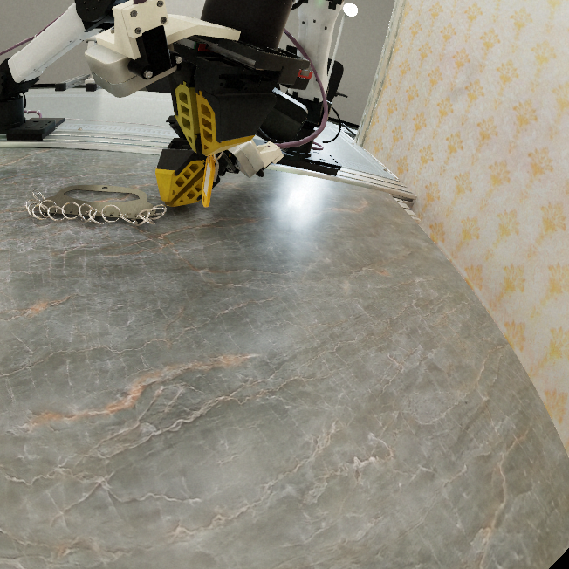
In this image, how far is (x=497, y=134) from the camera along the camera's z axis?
17.62 inches

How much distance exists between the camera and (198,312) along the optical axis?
0.256 meters

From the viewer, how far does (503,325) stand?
0.456 metres

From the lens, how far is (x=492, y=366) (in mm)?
313

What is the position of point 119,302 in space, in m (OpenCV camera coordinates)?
(-0.137, 0.018, 0.235)

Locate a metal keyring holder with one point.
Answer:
(59, 202)

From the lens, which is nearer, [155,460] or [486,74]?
[155,460]

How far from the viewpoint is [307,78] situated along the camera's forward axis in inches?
7.21

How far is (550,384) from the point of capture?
35.0cm

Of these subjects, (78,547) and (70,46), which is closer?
(78,547)

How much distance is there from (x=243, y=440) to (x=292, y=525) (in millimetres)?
67

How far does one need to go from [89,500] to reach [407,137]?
876 millimetres

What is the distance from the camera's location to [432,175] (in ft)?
2.082

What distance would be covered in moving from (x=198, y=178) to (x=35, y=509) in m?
0.356

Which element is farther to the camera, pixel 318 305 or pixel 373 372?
pixel 318 305

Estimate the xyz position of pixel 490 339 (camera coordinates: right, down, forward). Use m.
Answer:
(0.273, 0.079, 0.349)

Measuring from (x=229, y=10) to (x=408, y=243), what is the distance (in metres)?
0.423

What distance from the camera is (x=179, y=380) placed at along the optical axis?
0.206 metres
